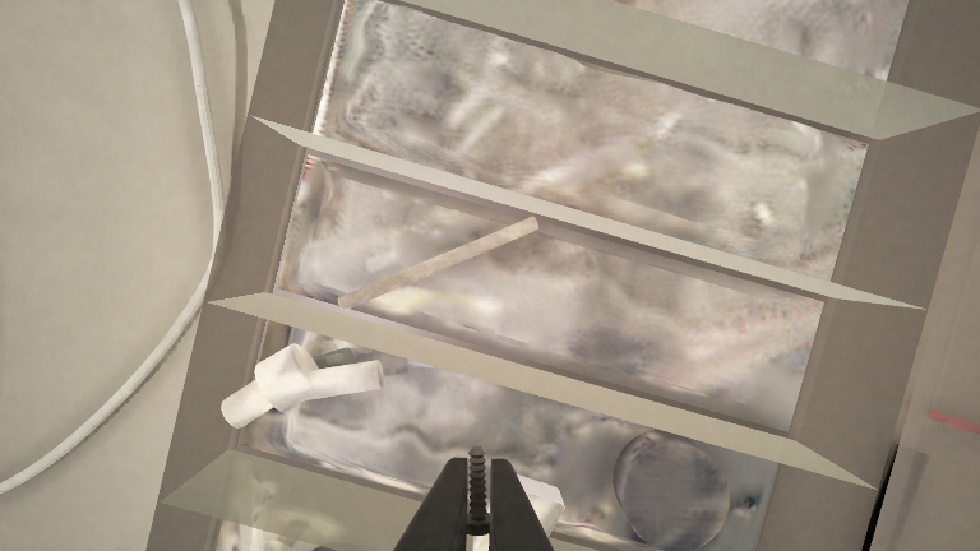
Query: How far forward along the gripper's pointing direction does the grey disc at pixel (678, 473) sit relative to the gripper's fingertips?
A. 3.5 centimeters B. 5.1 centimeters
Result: A
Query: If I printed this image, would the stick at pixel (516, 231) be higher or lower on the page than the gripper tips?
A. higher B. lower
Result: A
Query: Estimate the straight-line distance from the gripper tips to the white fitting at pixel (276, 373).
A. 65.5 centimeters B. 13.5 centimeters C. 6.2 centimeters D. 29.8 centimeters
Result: C
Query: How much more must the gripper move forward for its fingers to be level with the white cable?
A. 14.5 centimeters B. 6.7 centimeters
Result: B
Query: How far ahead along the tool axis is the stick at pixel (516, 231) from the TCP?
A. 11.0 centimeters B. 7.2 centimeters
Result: B
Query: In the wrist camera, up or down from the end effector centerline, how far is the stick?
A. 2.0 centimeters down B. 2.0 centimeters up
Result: B
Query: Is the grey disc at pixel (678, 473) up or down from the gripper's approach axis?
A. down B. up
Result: A
